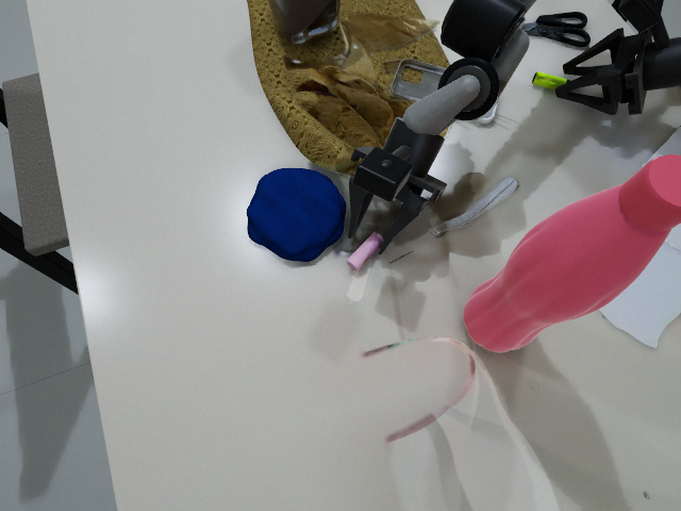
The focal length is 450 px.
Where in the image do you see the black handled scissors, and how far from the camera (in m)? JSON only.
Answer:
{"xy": [551, 29], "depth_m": 0.684}

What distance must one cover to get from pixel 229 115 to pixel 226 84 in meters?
0.055

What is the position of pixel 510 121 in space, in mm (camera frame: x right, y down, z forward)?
(236, -185, 626)

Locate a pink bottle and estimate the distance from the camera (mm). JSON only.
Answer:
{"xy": [580, 273], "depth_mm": 297}

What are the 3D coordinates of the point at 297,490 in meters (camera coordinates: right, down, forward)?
(-0.043, 0.232, 0.445)

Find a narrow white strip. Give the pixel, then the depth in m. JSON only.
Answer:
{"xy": [508, 184], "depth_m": 0.584}

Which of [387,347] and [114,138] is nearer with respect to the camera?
[387,347]

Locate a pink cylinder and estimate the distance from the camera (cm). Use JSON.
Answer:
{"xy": [372, 242], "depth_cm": 53.1}

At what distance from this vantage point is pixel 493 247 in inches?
21.72

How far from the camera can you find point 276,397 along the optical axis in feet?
1.570

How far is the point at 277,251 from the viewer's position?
0.531 metres

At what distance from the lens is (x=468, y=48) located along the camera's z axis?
429 millimetres

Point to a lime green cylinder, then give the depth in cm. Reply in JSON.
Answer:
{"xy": [543, 78], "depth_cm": 63.7}

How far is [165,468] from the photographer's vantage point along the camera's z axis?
45.0 centimetres

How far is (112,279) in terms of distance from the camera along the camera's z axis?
525 millimetres

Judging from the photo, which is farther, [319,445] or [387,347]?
[387,347]

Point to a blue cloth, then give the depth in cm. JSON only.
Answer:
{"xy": [298, 211], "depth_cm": 52.6}

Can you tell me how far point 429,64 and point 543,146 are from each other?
19.7cm

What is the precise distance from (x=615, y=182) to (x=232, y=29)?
0.586 meters

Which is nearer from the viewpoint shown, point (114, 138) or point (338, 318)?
point (338, 318)

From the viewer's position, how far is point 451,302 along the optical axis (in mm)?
523

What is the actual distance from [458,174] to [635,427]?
1.141 feet

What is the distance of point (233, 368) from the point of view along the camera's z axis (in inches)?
19.25
